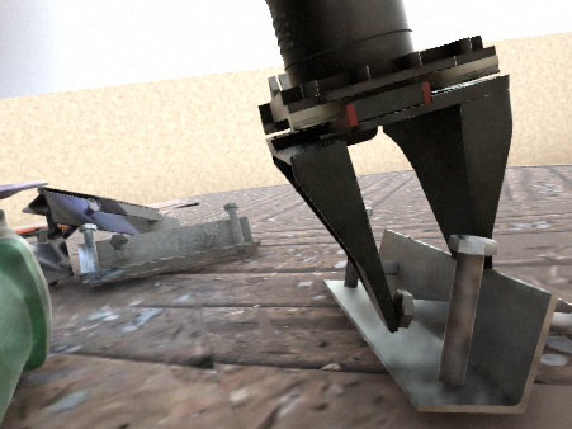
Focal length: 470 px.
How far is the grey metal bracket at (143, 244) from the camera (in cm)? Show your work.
Real size: about 16.5 cm
Opposite edges: (80, 257), (249, 224)
Size in the image = sqrt((249 - 80)^2 + (257 - 224)^2) = 172 px
Distance = focal length * real size / size in the image = 470 * 16.5 / 172 = 45.1 cm
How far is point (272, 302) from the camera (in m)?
0.310
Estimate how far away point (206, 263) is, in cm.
44.3
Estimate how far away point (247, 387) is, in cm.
20.4
